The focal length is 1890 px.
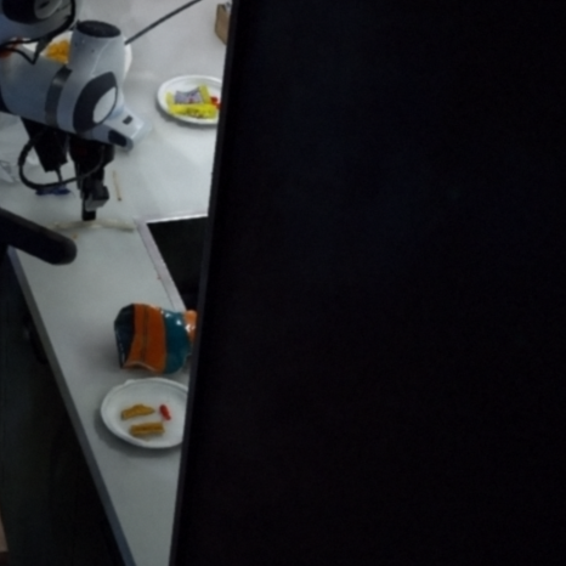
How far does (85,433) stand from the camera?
2658mm

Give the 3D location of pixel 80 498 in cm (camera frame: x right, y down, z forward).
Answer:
(-30.4, 32.4, 283.4)

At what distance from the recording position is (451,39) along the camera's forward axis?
140.0 centimetres

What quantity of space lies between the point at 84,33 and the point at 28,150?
196 millimetres

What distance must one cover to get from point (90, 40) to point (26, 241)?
806 mm

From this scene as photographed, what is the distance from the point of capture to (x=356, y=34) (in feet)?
5.157

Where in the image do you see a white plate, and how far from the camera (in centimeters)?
[158,396], 273.1 centimeters

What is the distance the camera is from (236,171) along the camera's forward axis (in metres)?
1.918

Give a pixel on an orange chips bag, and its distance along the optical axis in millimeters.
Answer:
(157, 354), 2749 millimeters

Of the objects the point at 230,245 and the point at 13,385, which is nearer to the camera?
the point at 230,245

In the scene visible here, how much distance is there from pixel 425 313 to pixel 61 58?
200.1cm

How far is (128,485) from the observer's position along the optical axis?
258.7 cm

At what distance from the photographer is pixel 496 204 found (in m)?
1.363

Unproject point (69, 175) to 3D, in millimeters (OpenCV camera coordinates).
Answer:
(-354, -179, 3137)

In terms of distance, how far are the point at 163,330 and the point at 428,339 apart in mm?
1264

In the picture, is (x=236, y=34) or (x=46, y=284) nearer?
(x=236, y=34)

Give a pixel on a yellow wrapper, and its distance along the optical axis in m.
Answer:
[185, 106], 3.314 m

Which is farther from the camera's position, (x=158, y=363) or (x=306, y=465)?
(x=158, y=363)

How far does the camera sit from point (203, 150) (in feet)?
10.630

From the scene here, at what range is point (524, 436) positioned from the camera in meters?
1.366
